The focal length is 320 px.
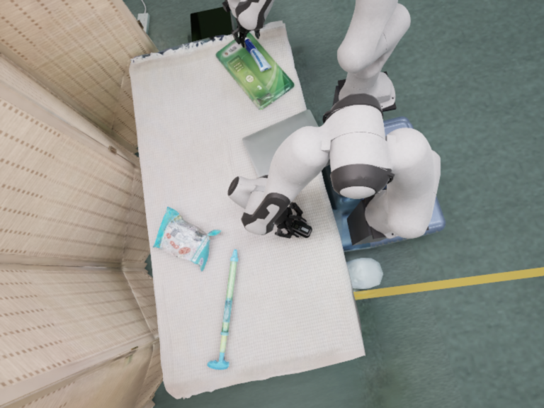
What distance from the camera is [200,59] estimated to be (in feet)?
4.692

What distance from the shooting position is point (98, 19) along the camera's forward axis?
1.255 meters

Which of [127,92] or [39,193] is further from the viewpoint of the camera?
[127,92]

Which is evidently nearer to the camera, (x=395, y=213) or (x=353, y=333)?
(x=395, y=213)

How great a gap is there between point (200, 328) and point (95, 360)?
1.214 feet

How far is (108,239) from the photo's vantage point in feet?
4.960

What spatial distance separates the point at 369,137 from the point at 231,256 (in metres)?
0.762

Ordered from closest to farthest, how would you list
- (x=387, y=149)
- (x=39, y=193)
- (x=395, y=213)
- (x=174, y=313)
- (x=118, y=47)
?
1. (x=387, y=149)
2. (x=395, y=213)
3. (x=39, y=193)
4. (x=174, y=313)
5. (x=118, y=47)

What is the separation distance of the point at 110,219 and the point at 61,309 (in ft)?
1.668

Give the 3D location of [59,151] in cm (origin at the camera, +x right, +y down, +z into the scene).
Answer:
(-68.9, -16.9, 103.1)

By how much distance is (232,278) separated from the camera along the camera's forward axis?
1183mm

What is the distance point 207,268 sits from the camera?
122.7cm

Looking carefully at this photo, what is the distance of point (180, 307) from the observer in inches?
47.43

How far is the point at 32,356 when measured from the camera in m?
0.766

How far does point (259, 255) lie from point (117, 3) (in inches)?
43.72

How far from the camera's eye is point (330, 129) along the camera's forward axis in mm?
646

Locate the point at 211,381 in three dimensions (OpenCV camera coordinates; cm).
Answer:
(-21.7, 63.5, 113.9)
